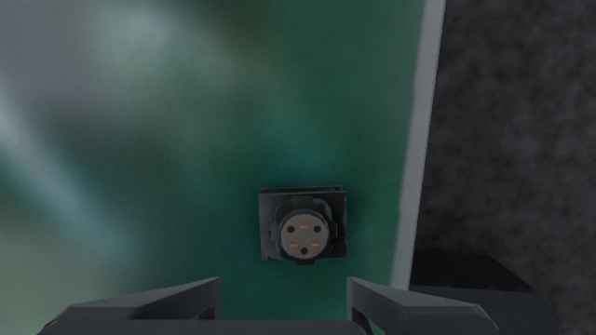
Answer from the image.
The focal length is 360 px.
**Question:** Please report the distance between the lens and point 265,211.
**Answer:** 21.4 cm

**Question:** Please report the distance between the lens and point 439,182.
**Answer:** 101.5 cm

**Question:** Please report the distance between the lens and point 316,207.
**Answer:** 20.5 cm

**Question:** Please report the distance between the lens and point 563,222.
**Answer:** 104.0 cm

**Question:** Please report the distance between the lens and point 91,333.
**Answer:** 7.4 cm

**Question:** Please report the distance between the lens and point 527,231.
**Answer:** 104.3 cm

**Question:** Quick one: depth of point 481,129?
**Answer:** 99.1 cm

